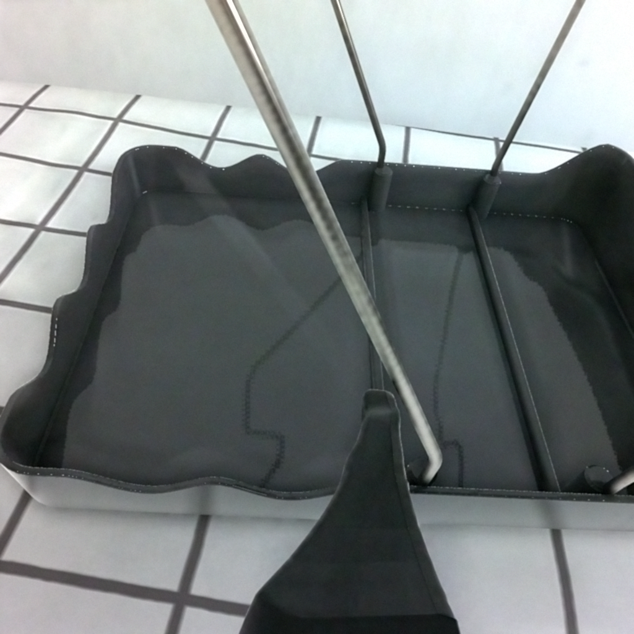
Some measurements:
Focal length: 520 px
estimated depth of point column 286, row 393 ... 160 millimetres
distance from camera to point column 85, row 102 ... 261 millimetres
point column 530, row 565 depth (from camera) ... 136 millimetres
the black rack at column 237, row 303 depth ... 182 millimetres
